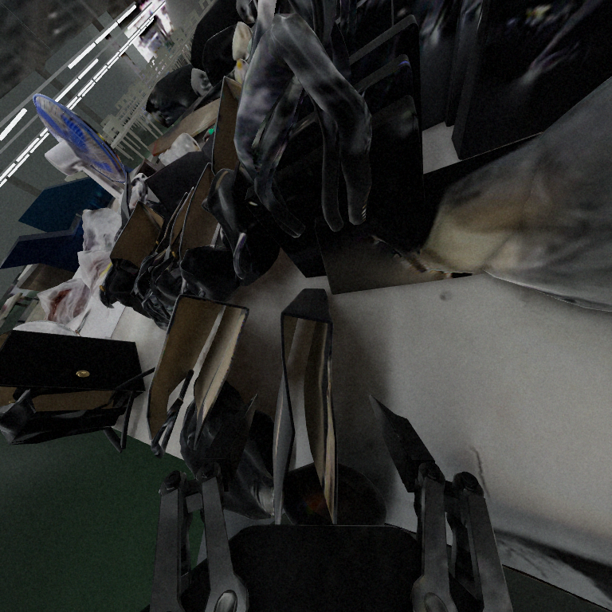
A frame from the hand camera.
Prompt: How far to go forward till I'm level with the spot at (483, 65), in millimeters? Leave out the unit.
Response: 160

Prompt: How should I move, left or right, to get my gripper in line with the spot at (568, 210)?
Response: right

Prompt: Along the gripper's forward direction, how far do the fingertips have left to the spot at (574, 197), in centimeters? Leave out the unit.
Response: 2.9

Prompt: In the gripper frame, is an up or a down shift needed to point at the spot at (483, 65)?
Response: up

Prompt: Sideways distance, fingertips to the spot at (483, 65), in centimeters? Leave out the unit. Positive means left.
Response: -21.7

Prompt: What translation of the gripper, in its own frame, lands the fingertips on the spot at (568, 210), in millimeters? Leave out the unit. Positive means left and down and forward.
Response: (-213, -146, 34)

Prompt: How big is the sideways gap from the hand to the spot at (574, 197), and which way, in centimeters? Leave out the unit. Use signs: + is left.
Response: -20.9

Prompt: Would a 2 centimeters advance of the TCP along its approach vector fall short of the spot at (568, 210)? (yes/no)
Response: yes

